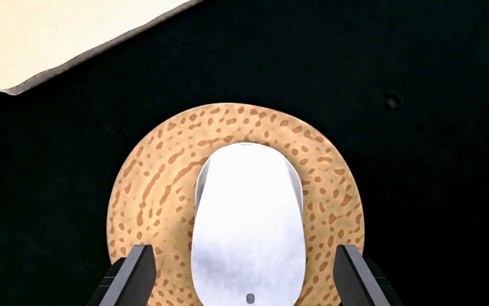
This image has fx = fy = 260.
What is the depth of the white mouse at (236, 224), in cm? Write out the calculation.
Real size ~ 5.3 cm
Edge pixels: (194, 224), (302, 224)
Size in pixels = 302 - 194 = 108 px
Distance from the camera = focal length * real size / size in pixels = 260 * 5.3 / 108 = 12.8 cm
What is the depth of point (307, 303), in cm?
15.7
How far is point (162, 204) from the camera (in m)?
0.153
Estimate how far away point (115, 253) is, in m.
0.155
